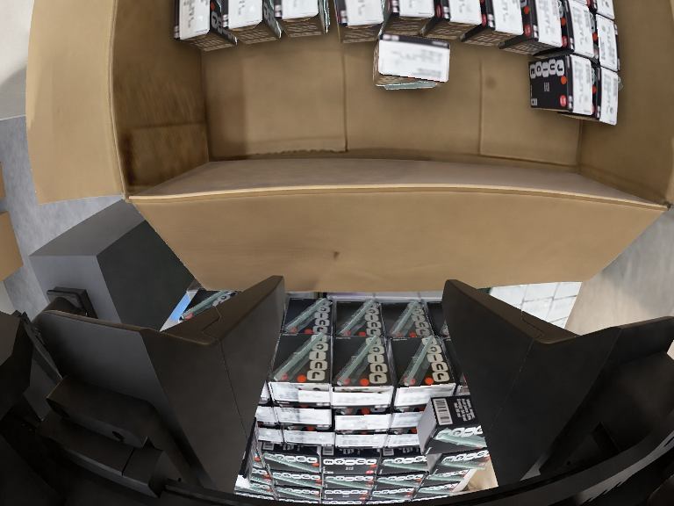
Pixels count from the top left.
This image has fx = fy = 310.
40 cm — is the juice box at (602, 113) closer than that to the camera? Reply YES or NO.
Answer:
YES
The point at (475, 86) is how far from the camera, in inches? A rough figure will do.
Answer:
9 in
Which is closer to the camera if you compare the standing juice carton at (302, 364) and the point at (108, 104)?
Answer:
The point at (108, 104)
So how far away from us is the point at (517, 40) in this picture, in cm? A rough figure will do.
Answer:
18 cm
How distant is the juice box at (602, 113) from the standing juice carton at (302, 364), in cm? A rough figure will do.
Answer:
34 cm
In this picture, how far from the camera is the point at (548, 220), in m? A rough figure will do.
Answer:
0.17 m
